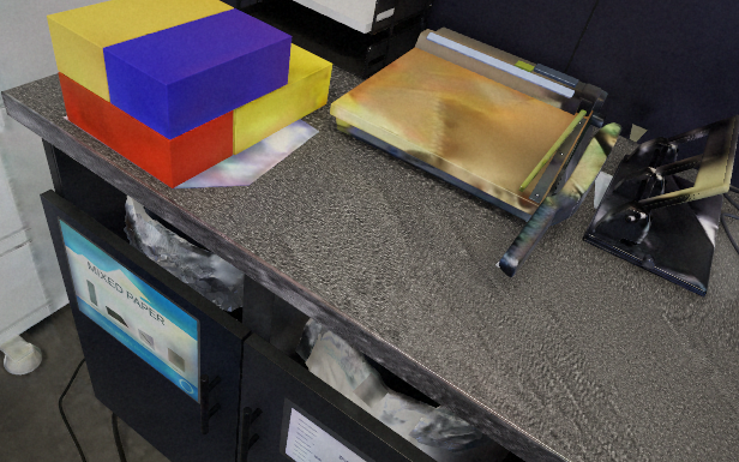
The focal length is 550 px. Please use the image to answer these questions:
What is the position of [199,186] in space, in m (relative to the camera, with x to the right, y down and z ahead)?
(-0.195, -0.051, 0.631)

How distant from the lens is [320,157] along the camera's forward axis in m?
0.717

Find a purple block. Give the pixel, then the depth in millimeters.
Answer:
(206,81), 577 millimeters

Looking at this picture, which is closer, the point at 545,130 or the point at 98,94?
the point at 98,94

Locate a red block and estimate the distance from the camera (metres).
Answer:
(214, 142), 0.639 metres

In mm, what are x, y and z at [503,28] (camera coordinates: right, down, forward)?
(227, -344, 929)

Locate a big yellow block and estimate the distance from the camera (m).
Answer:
[164, 11], 0.646 m

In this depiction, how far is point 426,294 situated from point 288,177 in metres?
0.230

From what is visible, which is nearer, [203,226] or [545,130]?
[203,226]

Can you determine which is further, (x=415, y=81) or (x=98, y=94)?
(x=415, y=81)

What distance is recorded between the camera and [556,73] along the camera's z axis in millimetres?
864

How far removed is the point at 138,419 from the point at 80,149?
679 millimetres

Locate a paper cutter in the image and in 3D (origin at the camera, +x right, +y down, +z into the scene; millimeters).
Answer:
[504, 106], at (198, -183, 806)

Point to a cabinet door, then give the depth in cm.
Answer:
[137, 328], 87.8 cm

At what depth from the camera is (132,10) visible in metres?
0.633

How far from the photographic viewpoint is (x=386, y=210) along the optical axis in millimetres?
664

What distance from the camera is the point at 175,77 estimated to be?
0.544 m

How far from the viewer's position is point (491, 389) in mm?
505

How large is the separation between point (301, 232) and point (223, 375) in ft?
0.999

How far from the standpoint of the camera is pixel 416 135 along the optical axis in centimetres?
70.0

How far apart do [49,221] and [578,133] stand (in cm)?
80.7

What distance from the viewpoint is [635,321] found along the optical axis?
604 mm
